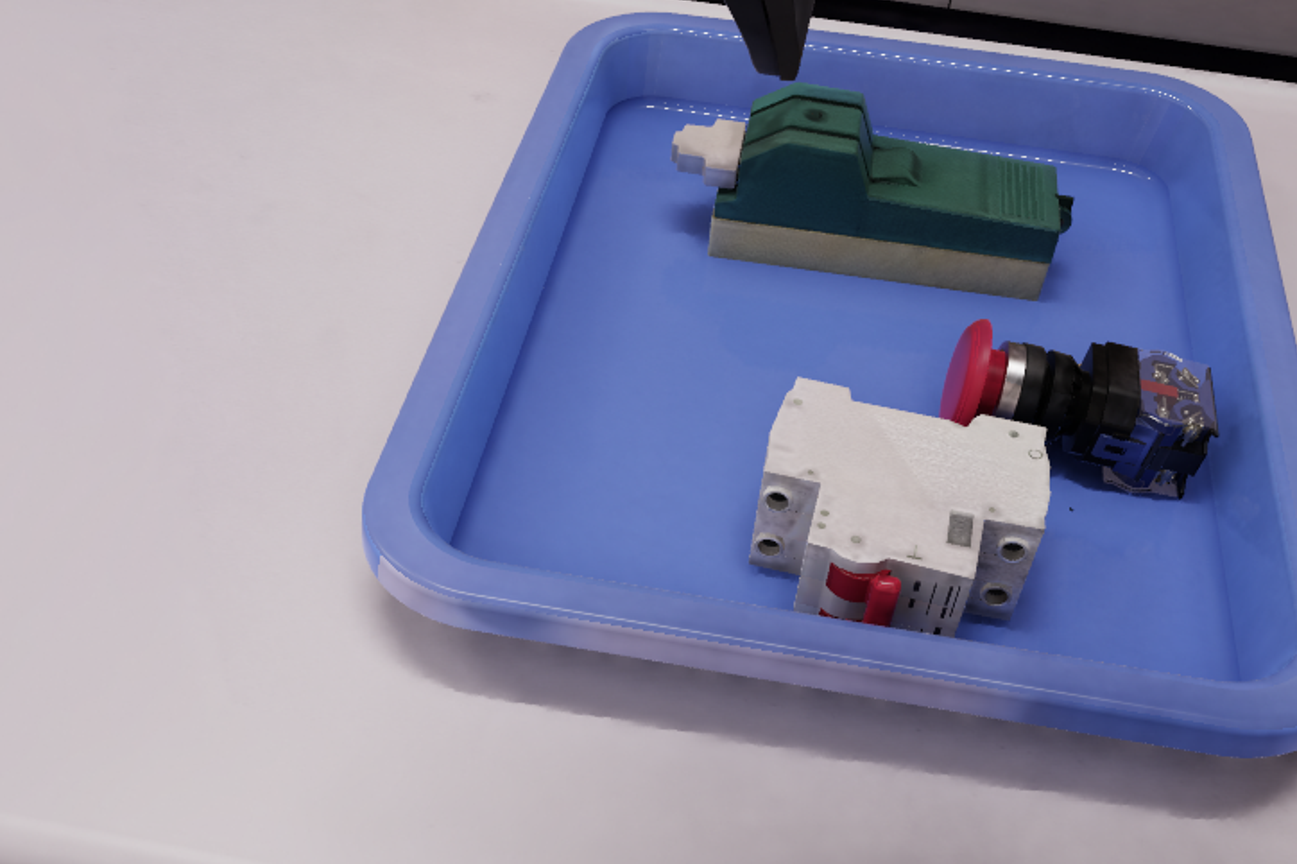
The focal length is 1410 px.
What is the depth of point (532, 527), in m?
0.410
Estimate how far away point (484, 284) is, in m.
0.438
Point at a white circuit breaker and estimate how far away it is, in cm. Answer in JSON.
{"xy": [900, 501], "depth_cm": 37.3}
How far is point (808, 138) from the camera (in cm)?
47.1
